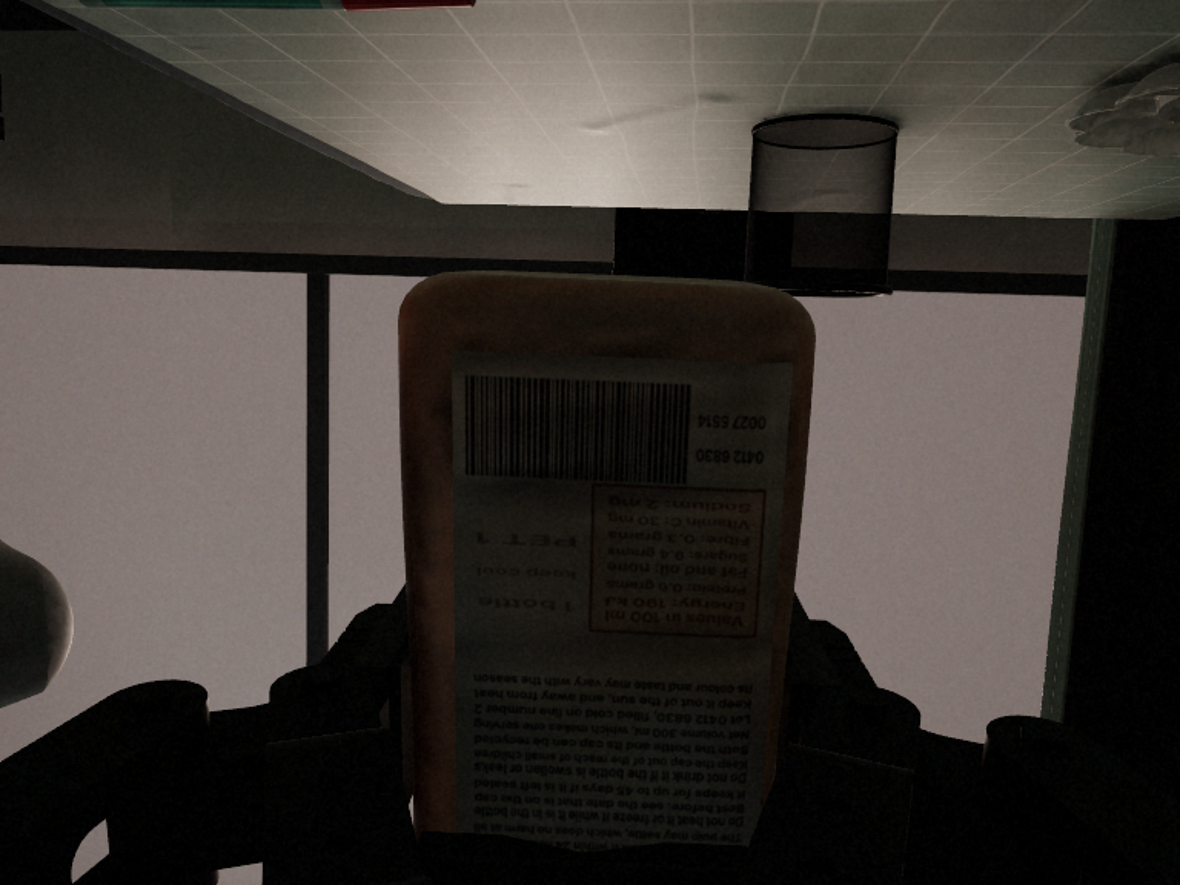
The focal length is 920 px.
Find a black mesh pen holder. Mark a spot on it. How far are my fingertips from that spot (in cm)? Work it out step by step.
Where the fingertips would meet: at (598, 646), depth ≈ 15.3 cm
Black mesh pen holder: at (807, 222), depth ≈ 51.0 cm
Forward = object depth − fingertip depth = 51.0 − 15.3 = 35.7 cm
Right of the fingertips ≈ 11.9 cm
Down from the fingertips ≈ -15.6 cm
Total distance = √(forward² + right² + down²) = √(35.7² + 11.9² + (-15.6)²) = 40.7 cm
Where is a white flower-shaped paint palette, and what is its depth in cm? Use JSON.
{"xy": [1137, 119], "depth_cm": 48.2}
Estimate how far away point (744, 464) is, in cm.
10.7
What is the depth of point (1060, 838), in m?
0.092
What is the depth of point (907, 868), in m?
0.106
